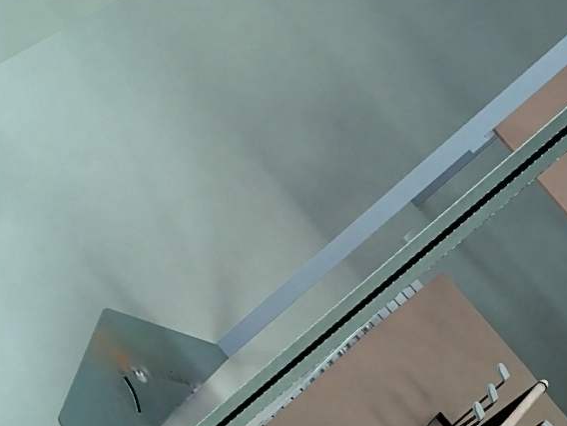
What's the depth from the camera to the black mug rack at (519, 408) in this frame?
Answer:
The camera is 4.36 metres from the black mug rack at (519, 408).
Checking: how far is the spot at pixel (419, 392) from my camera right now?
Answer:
About 4.56 metres from the camera.
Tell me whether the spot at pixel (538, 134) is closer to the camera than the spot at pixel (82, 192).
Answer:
Yes.
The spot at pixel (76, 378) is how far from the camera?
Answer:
5.27 metres or so.
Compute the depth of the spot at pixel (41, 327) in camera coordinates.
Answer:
5.31 metres, roughly.
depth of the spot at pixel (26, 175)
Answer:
The depth is 5.60 metres.
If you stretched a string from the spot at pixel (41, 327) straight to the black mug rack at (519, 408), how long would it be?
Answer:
Best guess: 1.24 metres.
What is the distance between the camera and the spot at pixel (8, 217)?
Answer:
Estimated at 5.46 metres.
